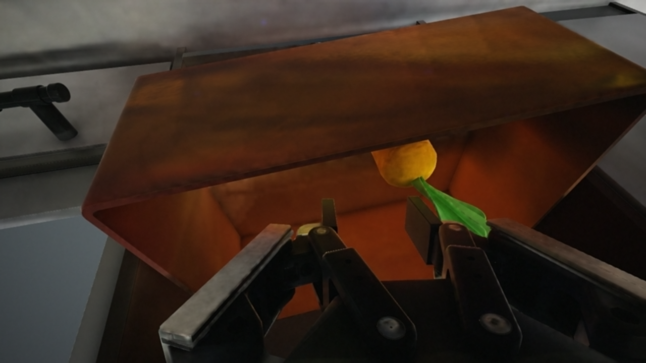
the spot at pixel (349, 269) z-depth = 8.8 centimetres
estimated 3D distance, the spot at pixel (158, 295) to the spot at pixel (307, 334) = 17.0 centimetres
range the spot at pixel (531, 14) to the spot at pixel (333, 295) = 24.6 centimetres
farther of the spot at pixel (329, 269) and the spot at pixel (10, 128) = the spot at pixel (10, 128)
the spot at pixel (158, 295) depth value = 19.8 centimetres
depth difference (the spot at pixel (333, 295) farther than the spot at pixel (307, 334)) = 2.2 centimetres
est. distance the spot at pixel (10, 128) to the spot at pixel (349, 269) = 36.3 centimetres
